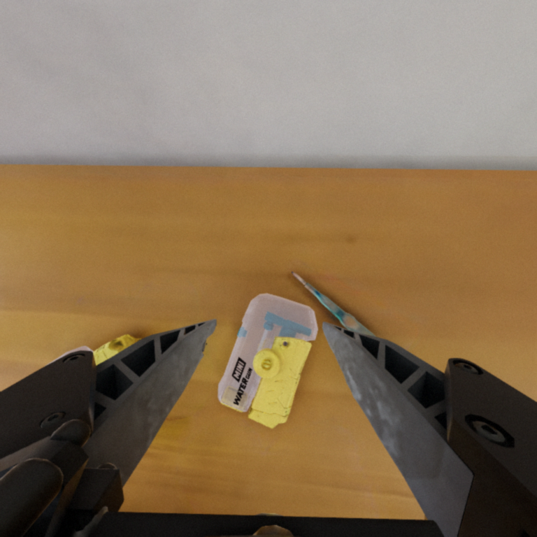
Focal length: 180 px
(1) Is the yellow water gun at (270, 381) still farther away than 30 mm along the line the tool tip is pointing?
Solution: no
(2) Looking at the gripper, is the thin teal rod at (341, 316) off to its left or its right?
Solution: right
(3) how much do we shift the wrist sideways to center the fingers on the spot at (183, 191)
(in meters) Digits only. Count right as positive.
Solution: -0.085
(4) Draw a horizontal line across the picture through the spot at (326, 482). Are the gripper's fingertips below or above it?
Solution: above
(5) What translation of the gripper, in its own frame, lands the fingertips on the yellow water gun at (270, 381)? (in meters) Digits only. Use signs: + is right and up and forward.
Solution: 0.001, -0.054, 0.013
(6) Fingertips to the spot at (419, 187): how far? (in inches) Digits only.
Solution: 7.0
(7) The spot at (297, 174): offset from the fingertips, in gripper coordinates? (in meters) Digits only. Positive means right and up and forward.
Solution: 0.025, 0.112, 0.074
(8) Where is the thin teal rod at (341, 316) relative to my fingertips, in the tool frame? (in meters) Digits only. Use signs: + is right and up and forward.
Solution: 0.060, -0.011, 0.035
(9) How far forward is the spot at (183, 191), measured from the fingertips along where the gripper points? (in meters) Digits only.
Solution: 0.076
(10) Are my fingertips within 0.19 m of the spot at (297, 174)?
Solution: yes
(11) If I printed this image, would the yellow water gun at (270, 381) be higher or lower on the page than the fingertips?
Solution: lower
